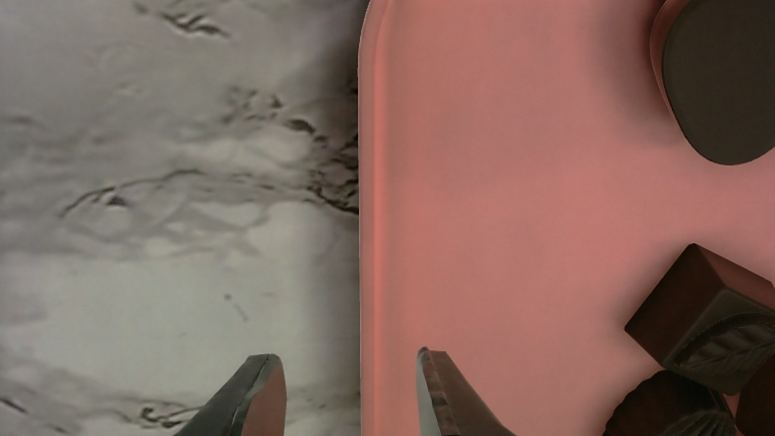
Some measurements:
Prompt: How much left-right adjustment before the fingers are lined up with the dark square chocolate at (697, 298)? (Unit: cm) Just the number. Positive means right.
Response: 7.5

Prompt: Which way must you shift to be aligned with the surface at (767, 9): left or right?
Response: right

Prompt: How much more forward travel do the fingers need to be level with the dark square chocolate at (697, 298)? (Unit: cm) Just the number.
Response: 3.2

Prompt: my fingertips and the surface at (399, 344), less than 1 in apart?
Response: No

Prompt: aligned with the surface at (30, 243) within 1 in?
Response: No

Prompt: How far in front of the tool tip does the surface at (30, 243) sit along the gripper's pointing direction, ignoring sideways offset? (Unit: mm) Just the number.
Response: 38

